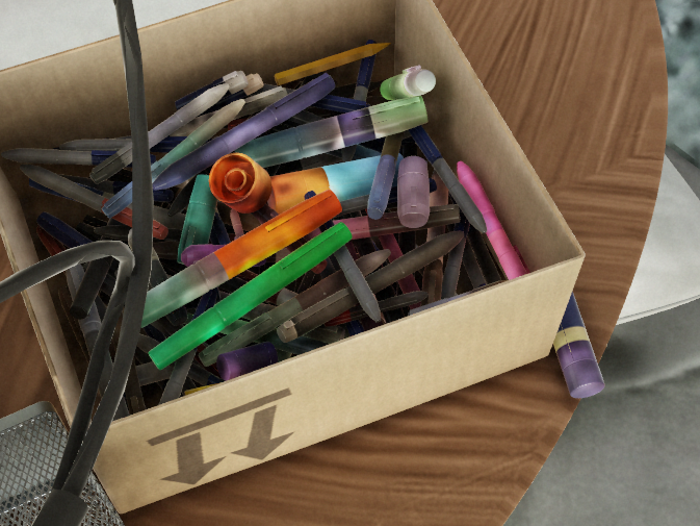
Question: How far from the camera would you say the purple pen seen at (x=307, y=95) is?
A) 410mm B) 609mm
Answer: B

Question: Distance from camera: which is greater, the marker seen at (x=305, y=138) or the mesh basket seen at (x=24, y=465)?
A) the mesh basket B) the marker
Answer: B

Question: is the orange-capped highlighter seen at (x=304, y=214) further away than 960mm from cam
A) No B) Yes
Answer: A

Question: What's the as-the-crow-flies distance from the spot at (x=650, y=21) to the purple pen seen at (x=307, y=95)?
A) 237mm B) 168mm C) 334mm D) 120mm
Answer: A

